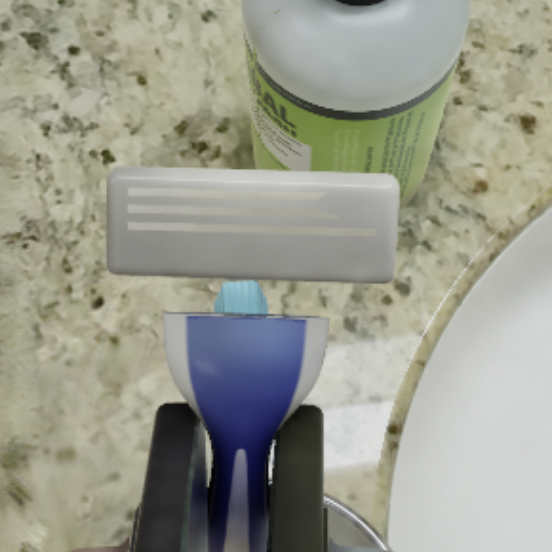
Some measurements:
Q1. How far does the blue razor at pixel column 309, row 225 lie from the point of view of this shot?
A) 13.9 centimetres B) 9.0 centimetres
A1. A

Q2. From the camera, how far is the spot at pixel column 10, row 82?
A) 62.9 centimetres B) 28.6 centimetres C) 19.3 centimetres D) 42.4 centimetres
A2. D

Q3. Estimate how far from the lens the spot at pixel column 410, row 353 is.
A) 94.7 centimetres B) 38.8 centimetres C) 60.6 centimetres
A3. B

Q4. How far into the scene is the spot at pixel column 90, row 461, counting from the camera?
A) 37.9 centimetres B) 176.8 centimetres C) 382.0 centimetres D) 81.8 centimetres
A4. A

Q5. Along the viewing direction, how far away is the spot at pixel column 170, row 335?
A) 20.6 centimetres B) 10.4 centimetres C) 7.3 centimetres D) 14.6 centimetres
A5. D

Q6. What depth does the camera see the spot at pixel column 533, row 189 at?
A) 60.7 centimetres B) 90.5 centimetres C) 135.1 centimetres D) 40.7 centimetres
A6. D

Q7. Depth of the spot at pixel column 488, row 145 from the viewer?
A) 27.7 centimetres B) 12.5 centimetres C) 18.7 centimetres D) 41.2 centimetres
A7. D

